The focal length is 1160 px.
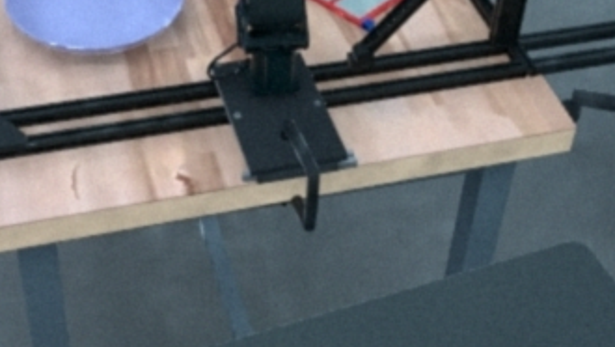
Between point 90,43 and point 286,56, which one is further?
point 90,43

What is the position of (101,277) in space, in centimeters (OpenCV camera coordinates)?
(-40.5, 20.3, 229.4)

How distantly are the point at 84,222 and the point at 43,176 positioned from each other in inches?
3.29

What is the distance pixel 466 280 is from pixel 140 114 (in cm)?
54.3

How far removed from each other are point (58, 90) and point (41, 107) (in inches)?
2.44

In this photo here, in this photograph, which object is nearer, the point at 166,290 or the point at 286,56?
the point at 286,56

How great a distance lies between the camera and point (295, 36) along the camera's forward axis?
1476mm

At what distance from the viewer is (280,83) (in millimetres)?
1508

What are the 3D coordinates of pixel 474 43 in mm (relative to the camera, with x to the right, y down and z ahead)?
(238, -185, 1645)

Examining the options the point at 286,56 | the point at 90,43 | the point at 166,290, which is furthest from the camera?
the point at 166,290

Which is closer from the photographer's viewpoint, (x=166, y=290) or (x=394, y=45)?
(x=394, y=45)

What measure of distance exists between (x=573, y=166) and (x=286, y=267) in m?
0.717

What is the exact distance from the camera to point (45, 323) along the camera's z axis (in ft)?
5.196

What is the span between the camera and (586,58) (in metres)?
1.635

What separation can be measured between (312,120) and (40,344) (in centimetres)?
49.5

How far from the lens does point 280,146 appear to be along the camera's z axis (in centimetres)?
145.2

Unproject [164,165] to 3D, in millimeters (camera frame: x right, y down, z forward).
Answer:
(-180, -11, 1462)

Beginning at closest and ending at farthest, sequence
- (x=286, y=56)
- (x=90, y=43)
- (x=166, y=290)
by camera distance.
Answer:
(x=286, y=56), (x=90, y=43), (x=166, y=290)

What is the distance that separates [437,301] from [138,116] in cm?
54.0

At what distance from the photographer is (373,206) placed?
8.117 ft

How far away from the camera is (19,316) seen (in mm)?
2214

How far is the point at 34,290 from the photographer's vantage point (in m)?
1.531

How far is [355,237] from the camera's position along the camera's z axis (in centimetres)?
240.6
